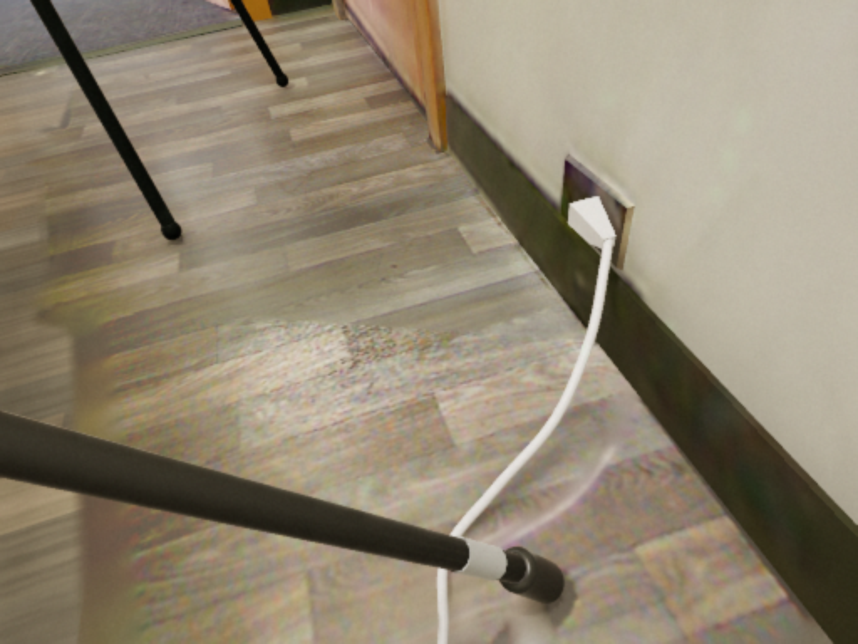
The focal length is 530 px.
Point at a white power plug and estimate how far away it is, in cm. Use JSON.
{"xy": [589, 220], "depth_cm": 46.7}
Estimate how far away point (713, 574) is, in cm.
39.8
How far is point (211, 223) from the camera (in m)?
0.832
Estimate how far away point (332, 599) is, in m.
0.415
